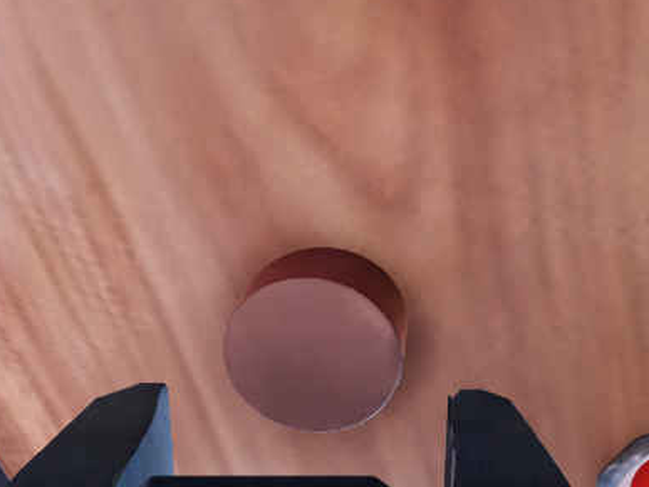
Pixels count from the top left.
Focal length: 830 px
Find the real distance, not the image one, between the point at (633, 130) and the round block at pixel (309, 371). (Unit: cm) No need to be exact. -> 9 cm
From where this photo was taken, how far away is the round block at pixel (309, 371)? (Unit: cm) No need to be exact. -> 19 cm
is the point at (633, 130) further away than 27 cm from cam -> no
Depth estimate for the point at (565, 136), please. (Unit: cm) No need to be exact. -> 18 cm
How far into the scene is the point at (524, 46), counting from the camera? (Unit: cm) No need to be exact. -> 17 cm
